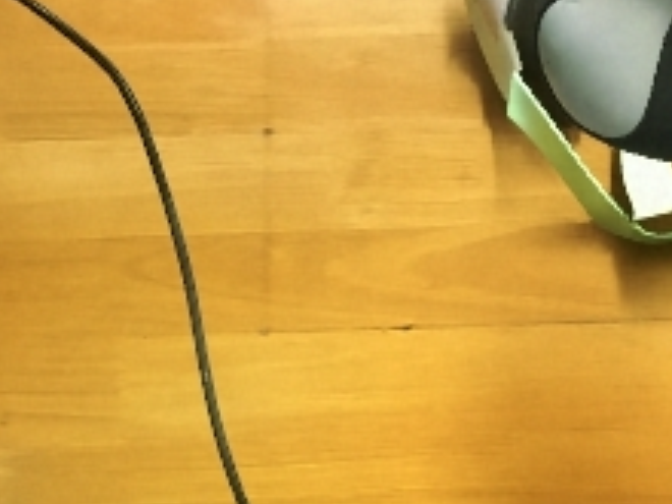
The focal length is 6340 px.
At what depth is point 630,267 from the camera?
3.063m

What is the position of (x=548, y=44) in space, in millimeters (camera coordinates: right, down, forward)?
(86, -85, 2582)

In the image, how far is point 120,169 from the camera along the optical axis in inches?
123.51

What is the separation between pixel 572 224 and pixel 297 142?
152mm

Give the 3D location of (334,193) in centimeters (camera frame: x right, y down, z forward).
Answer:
(-0.1, -2.9, 311.5)

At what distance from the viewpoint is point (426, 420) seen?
9.792ft

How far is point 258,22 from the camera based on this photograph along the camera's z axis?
10.572 ft

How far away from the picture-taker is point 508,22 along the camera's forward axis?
10.198ft

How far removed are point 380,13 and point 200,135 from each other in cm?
13.0

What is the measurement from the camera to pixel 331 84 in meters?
3.182

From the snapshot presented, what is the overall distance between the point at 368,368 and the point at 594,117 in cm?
45.8

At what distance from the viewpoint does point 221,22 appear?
3224 millimetres

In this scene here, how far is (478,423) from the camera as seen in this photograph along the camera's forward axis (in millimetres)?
2981

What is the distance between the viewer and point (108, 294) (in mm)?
3065

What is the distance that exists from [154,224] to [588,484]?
0.941 feet

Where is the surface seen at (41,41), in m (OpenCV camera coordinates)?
(-0.149, -0.107, 3.219)
